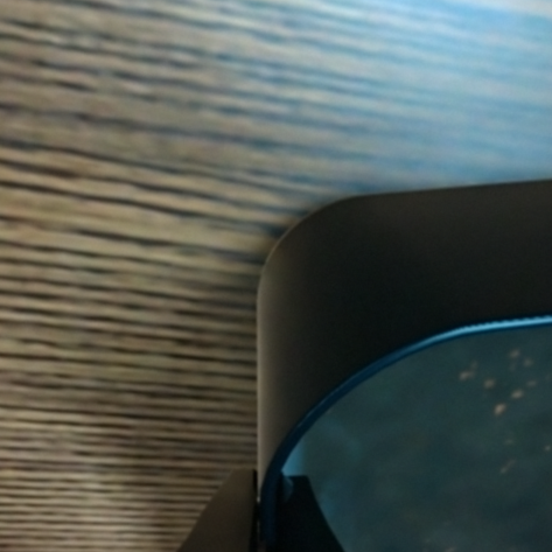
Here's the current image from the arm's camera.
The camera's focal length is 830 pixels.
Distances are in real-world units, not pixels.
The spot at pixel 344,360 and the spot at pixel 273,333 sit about 20 millimetres from each other.
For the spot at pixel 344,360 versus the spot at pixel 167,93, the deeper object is the spot at pixel 167,93.
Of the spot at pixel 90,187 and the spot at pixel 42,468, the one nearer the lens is the spot at pixel 90,187.
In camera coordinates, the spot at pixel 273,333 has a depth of 104 millimetres.
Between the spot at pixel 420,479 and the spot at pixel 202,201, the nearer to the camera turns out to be the spot at pixel 202,201.
